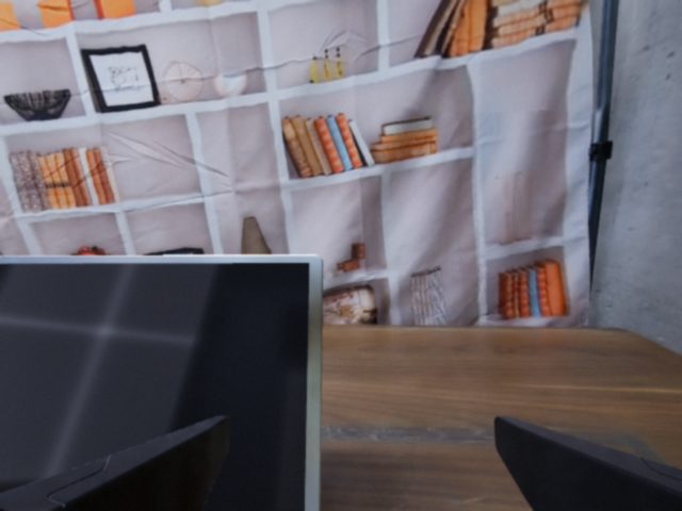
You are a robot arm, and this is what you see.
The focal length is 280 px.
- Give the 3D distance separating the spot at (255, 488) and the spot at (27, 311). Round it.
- 18 cm
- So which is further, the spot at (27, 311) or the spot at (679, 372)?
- The spot at (679, 372)
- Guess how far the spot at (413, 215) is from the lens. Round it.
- 54 cm
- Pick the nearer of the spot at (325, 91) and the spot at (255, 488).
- The spot at (255, 488)
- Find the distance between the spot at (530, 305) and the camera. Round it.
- 57 cm
